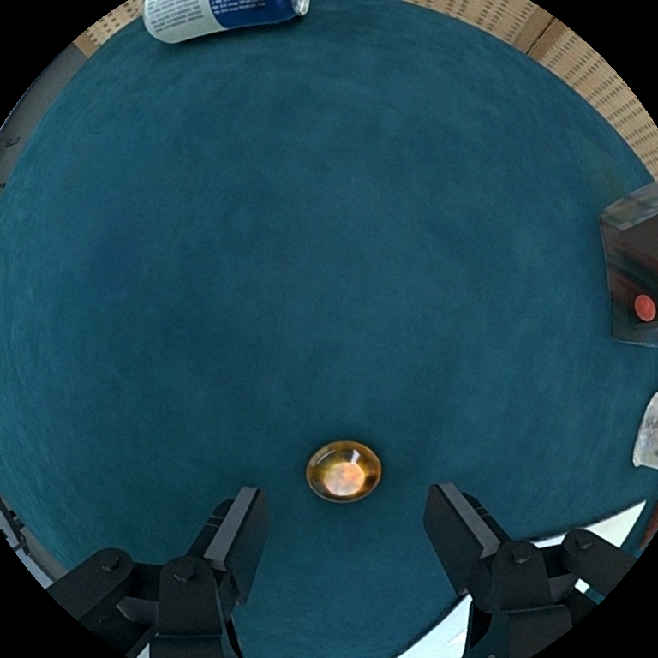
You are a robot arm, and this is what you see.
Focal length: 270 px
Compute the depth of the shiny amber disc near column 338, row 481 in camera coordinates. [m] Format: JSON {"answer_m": 0.093}
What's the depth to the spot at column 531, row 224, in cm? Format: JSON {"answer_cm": 10.1}
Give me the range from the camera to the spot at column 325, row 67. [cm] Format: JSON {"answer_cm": 10.0}
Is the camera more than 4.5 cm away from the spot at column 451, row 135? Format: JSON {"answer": true}
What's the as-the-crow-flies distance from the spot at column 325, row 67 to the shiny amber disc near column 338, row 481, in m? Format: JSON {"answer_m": 0.212}
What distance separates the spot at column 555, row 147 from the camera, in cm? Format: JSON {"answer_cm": 10.0}
